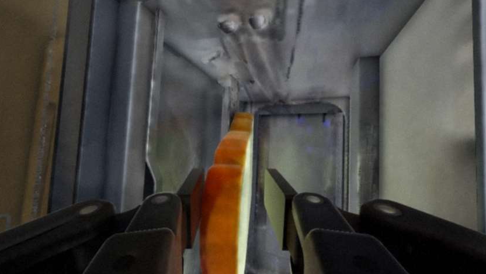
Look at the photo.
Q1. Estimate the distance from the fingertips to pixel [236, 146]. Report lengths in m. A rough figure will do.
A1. 0.03 metres.

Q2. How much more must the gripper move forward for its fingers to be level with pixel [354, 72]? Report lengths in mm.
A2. 61 millimetres.

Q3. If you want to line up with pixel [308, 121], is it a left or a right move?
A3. Right.

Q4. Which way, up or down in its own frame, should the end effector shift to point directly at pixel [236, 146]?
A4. Up.

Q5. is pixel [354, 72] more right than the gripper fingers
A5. Yes.

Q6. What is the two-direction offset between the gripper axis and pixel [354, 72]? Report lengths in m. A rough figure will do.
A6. Right: 0.11 metres, up: 0.07 metres.

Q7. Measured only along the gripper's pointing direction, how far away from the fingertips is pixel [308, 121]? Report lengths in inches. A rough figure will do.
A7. 7 inches.

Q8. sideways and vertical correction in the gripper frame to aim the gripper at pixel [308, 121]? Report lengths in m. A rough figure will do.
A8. Right: 0.12 metres, up: 0.03 metres.

